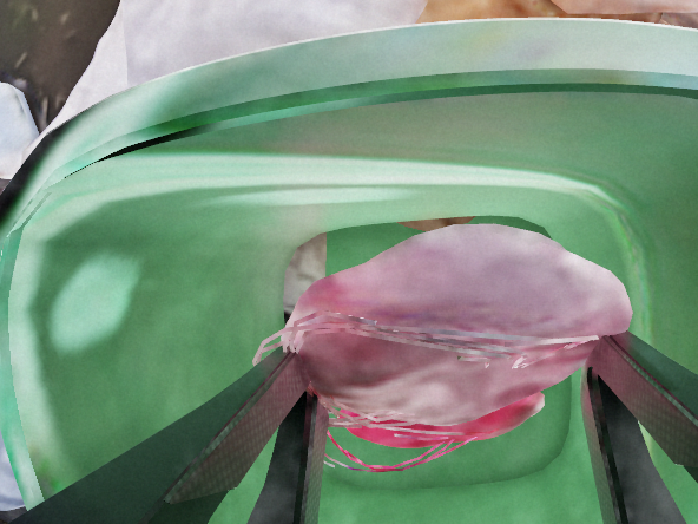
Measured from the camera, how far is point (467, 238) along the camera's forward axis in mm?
68

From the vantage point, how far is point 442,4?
141mm

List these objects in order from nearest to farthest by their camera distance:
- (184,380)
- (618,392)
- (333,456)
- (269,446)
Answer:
1. (618,392)
2. (184,380)
3. (269,446)
4. (333,456)

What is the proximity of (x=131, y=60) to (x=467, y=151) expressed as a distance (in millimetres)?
108

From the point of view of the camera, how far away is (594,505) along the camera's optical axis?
0.449 ft

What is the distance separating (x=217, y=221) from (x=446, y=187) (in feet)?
0.193

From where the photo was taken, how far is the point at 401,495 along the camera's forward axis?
19.5 cm

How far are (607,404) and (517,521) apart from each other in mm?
113

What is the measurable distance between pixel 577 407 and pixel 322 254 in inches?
5.30

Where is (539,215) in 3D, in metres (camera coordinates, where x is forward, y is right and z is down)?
(0.156, 0.072, -0.018)

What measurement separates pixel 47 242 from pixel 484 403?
98mm

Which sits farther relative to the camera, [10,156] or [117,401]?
[10,156]

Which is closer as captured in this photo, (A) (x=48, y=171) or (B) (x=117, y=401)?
(A) (x=48, y=171)

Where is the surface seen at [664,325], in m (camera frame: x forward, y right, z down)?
(0.096, 0.084, 0.018)

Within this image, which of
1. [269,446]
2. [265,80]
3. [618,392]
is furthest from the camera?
[269,446]

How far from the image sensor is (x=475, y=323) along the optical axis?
7.1 centimetres

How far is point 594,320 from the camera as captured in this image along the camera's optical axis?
71 mm

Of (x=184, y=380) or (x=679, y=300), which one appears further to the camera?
(x=184, y=380)

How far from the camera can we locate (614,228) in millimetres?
111

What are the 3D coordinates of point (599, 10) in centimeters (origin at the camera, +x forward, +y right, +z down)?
(11.4, 8.1, -8.7)

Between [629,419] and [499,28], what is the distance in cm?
8.2

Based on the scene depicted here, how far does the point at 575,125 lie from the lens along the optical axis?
4.9cm

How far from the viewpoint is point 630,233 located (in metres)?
0.103
